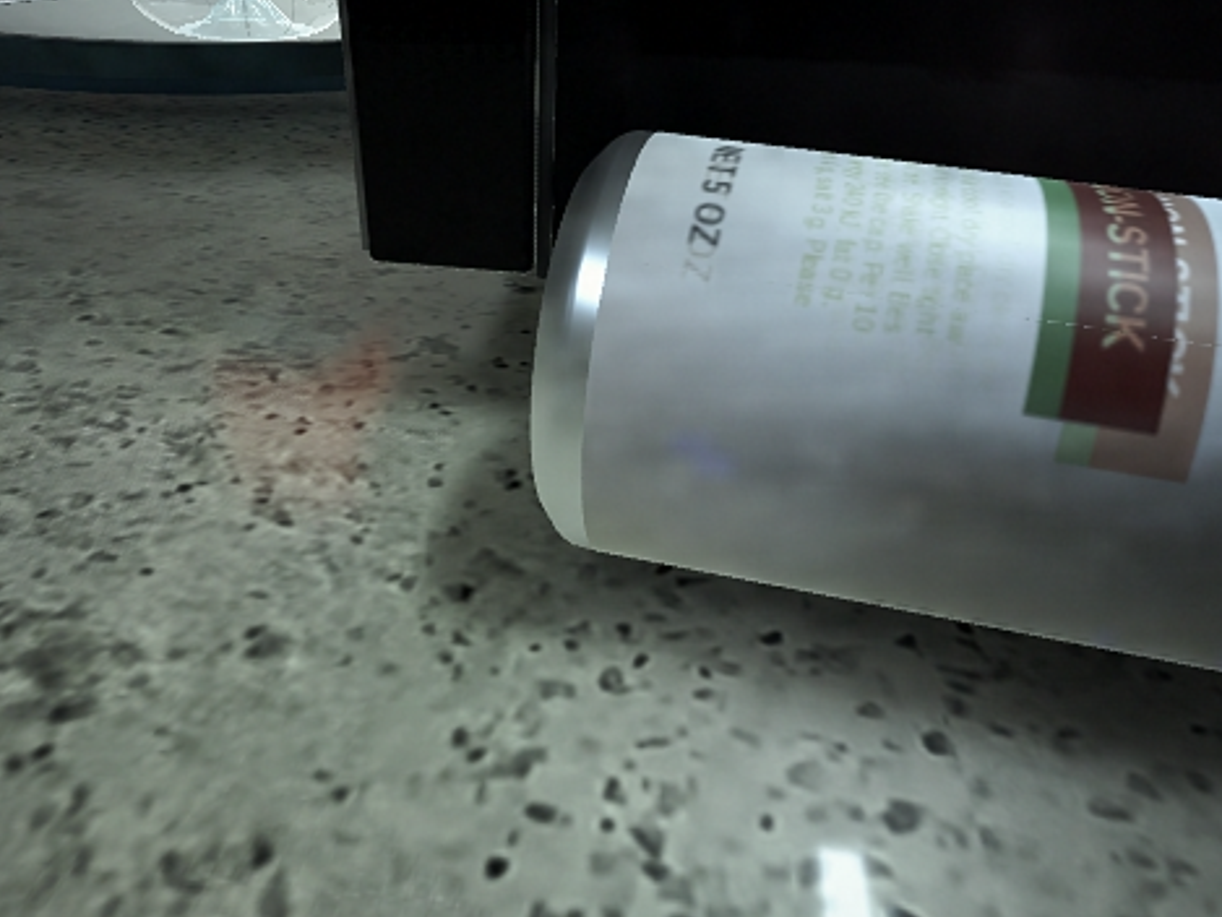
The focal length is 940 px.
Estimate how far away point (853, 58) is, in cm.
12.4
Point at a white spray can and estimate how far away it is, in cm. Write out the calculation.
Location: (1035, 480)
Edges: (981, 625), (1035, 177)
Size in pixels = sqrt((1035 - 981)^2 + (625 - 177)^2) = 451 px
Actual size ≈ 4.8 cm
Depth = focal length * actual size / size in pixels = 940 * 4.8 / 451 = 10.0 cm
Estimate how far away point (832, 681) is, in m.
0.11
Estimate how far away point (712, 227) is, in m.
0.10
